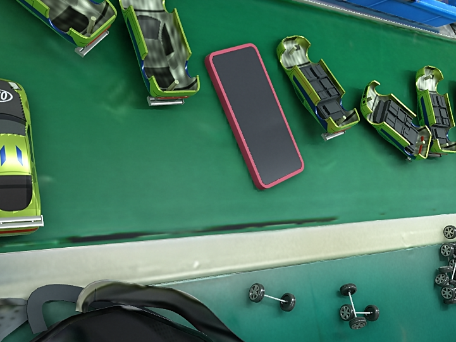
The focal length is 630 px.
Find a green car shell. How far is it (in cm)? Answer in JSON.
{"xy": [386, 117], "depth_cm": 87.2}
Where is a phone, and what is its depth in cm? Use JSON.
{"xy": [248, 102], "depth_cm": 73.5}
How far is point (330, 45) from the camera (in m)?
0.87
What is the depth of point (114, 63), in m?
0.64
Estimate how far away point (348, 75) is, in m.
0.88
